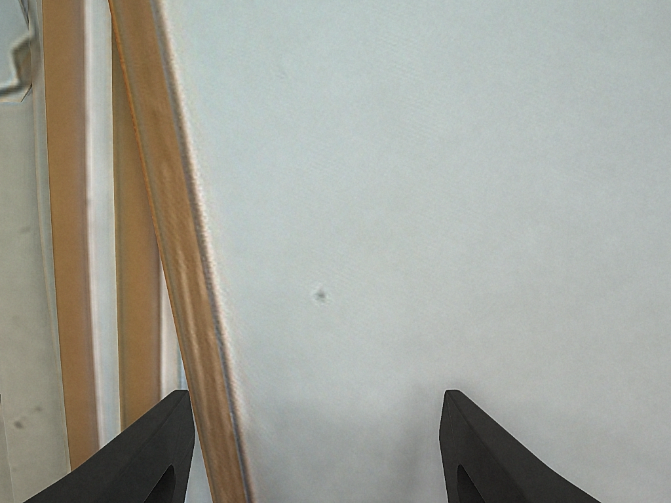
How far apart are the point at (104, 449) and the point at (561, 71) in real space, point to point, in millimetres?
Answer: 111 mm
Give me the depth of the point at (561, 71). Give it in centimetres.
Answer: 10.6 cm
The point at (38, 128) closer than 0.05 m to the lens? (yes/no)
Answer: no
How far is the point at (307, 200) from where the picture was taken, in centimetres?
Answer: 11.2 cm
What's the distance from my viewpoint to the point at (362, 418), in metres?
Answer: 0.125 m
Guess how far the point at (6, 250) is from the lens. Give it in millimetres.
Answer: 143 mm
